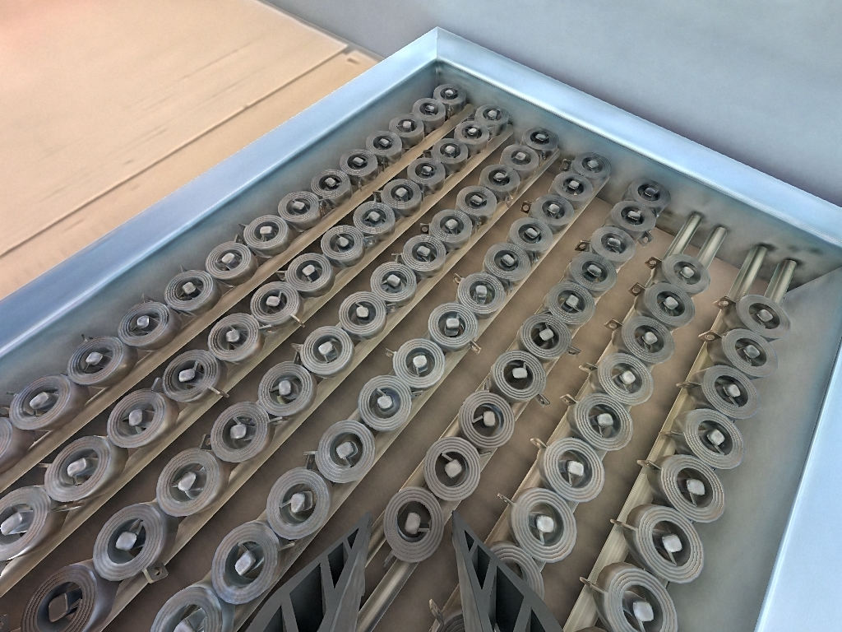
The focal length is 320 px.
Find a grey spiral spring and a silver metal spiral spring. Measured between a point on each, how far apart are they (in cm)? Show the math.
Grey spiral spring: at (400, 538), depth ~ 10.4 cm
Silver metal spiral spring: at (427, 376), depth ~ 12.7 cm
Gap across the image ~ 5.0 cm
Depth gap = 12.7 - 10.4 = 2.3 cm
Straight-line distance = sqrt(gap across the image**2 + depth gap**2) = sqrt(5.0**2 + 2.3**2) = 5.5 cm
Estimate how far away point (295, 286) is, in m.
0.14
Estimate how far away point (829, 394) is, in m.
0.12
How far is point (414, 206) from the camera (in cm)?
16.7
